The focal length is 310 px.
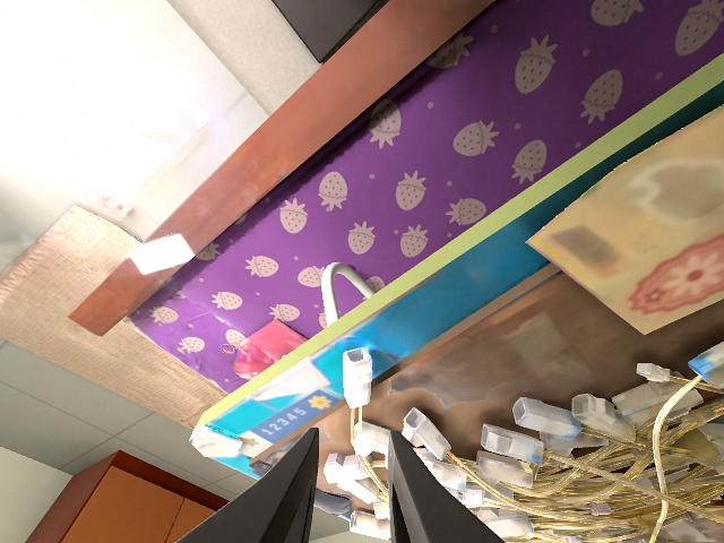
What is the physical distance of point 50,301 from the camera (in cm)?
107.7

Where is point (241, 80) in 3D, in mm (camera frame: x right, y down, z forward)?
(-213, -336, 555)

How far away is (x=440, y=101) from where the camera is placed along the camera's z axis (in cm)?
33.3

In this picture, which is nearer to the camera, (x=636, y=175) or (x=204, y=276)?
(x=636, y=175)

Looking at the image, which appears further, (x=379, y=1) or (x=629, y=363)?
(x=379, y=1)

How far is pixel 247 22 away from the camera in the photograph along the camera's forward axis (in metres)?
0.502

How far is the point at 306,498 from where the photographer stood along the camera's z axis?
0.088 metres

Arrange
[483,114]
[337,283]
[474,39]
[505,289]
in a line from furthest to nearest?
[337,283]
[483,114]
[474,39]
[505,289]

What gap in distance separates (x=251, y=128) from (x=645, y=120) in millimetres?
817

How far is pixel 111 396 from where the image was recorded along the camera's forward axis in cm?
137.8

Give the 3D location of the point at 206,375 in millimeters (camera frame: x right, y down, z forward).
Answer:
(-291, 194, 589)

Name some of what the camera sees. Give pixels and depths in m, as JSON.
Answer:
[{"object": "white wire connector", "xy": [353, 365], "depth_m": 0.130}]

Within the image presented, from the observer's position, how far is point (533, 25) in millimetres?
297

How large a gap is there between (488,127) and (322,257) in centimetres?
25.6

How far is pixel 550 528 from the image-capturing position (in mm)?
179

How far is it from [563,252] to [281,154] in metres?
0.318

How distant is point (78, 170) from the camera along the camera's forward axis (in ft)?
2.734

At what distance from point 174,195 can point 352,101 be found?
2.437ft
